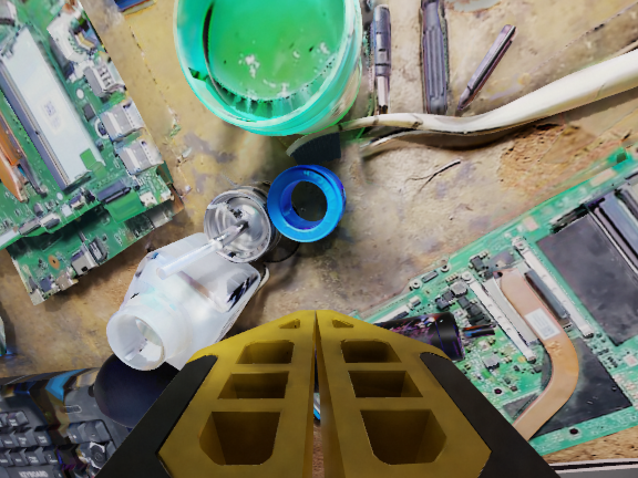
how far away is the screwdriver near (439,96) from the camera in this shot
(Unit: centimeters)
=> ~14.7 cm
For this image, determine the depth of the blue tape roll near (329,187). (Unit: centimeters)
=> ~15.8 cm
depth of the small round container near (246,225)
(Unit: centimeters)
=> ~17.7 cm
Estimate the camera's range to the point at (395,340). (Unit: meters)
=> ~0.072 m
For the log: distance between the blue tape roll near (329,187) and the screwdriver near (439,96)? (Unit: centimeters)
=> ~6.4 cm
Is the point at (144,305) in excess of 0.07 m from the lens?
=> Yes
